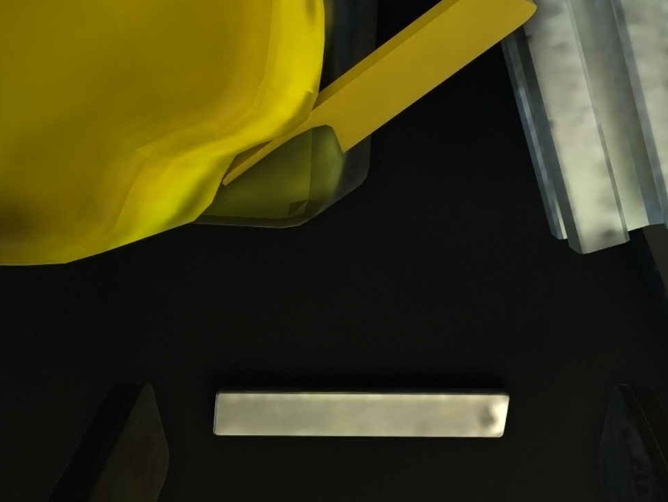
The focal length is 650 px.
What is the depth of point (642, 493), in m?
0.10
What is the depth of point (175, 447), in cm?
13.4
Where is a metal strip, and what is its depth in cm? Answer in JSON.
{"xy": [329, 410], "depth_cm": 12.9}
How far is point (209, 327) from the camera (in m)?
0.13
